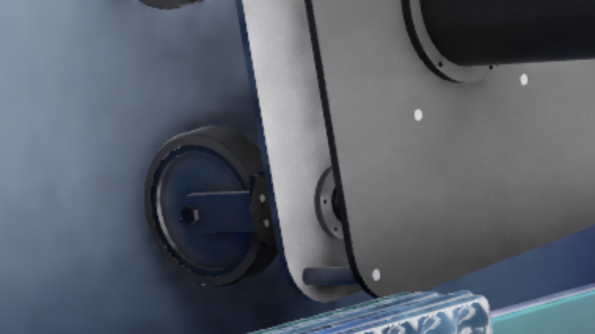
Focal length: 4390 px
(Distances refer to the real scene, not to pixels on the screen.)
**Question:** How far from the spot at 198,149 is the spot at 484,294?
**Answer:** approximately 2.2 ft

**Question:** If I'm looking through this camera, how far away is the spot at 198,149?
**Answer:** approximately 16.1 ft

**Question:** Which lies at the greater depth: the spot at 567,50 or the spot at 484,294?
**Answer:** the spot at 484,294

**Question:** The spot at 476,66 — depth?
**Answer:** approximately 15.8 ft

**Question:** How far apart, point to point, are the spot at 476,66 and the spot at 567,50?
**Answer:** approximately 0.6 ft

